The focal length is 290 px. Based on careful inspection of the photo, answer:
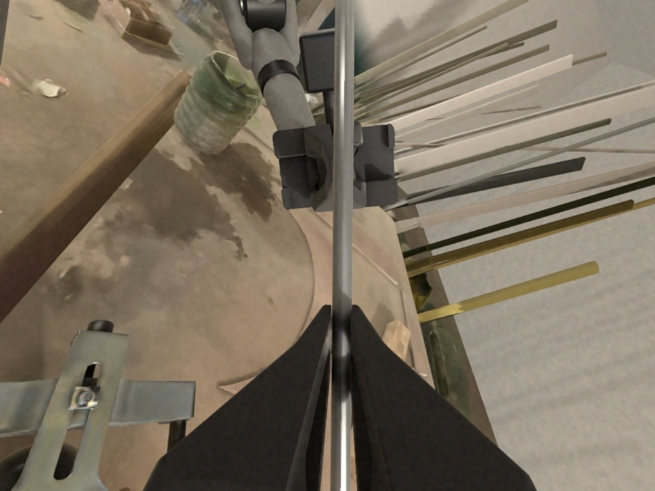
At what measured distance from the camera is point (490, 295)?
157.5 cm

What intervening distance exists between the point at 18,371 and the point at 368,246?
94.0cm

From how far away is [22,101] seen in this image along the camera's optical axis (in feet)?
4.189

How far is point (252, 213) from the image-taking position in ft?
2.454

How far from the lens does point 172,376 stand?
16.84 inches

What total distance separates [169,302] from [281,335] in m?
0.227

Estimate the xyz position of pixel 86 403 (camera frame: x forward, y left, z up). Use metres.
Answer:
(0.159, 0.131, -0.086)

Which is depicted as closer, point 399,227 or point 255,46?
point 255,46

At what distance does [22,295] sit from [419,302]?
72.27 inches

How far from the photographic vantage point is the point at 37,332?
0.351 m

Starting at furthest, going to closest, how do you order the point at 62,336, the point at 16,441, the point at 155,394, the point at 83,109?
1. the point at 83,109
2. the point at 62,336
3. the point at 16,441
4. the point at 155,394

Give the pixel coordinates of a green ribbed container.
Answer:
(217, 76)

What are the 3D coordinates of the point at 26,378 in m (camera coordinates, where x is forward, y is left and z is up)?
(0.326, 0.335, -0.149)

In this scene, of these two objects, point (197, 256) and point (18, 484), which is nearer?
point (18, 484)

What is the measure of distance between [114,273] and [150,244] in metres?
0.081

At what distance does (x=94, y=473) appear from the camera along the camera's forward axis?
15.0 cm

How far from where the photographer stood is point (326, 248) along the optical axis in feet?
2.943

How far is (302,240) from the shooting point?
838 millimetres
